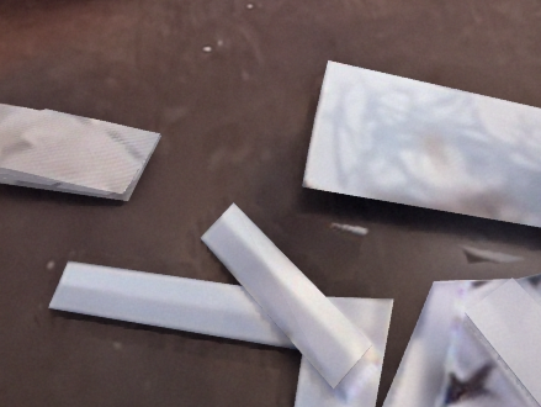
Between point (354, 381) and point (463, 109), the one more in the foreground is point (354, 381).
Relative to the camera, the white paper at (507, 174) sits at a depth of 133 mm.
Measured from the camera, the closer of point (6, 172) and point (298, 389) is point (298, 389).
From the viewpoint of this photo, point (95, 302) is 145 mm away.
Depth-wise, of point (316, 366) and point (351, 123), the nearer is point (316, 366).
